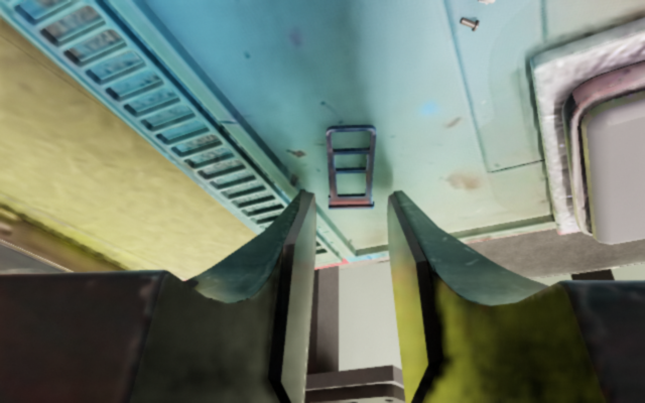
How far would the fingers have to move in a straight line to touch the sim tray at (353, 200) in centimetres? Leave out the unit.
Answer:
1.6
Camera view: the surface at (234, 155) left or right of the gripper?
Answer:
left
Could you tell me how far to the left or right the surface at (463, 9) is from the fingers in centimetres? Leave out the unit. Use signs: + is left.
Answer:
-2.2
How far forward until the jaws are level with the surface at (234, 155) in centimetres? Leave out the unit.
Answer:
0.5
how far from the surface at (497, 151) are the gripper tips right now
[centimetres] Leave out the unit.
Answer:
4.7
how far forward must the claw go to be level with the surface at (463, 9)
[centimetres] Leave out the unit.
Answer:
0.7
